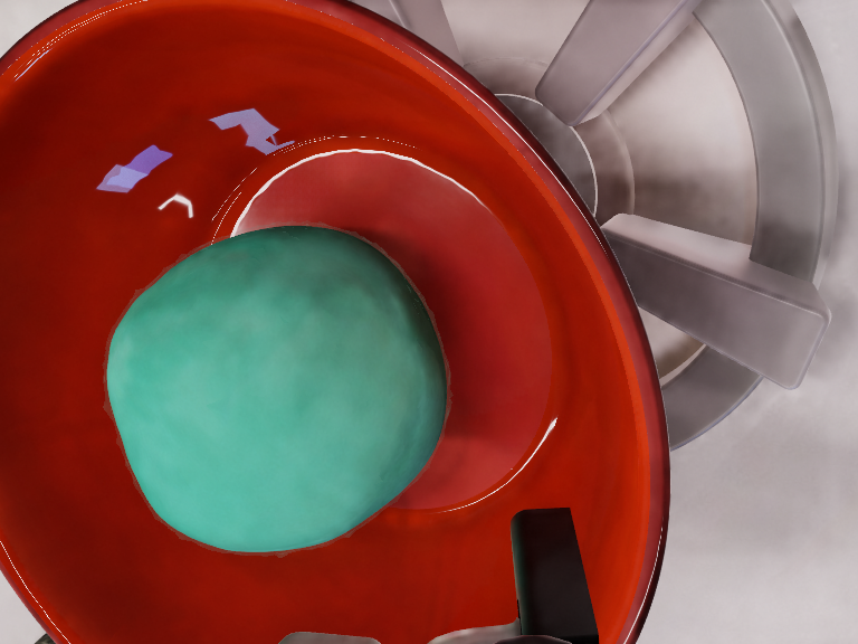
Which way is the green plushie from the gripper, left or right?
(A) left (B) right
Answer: A
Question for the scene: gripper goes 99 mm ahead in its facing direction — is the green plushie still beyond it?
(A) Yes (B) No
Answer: B
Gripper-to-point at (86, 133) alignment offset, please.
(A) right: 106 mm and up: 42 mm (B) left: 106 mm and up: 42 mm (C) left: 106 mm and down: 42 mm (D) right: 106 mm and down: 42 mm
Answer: B
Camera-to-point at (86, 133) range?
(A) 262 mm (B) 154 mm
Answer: A
